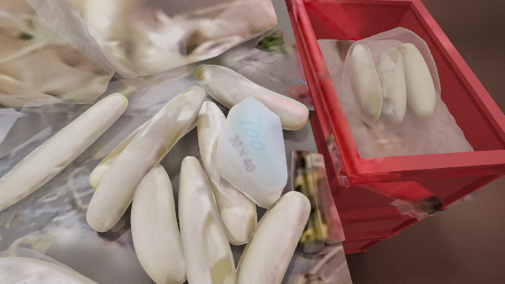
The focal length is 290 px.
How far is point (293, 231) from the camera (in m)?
0.443
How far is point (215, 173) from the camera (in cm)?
47.5
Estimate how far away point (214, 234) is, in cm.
42.1
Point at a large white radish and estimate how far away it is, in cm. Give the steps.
Position in the image: (278, 242)
Edge pixels: (254, 232), (295, 249)
Apparent size = √((295 - 254)² + (249 - 232)²) = 44 px
True size ≈ 6.7 cm
Depth = focal length · true size / apparent size = 290 · 6.7 / 44 = 44.2 cm
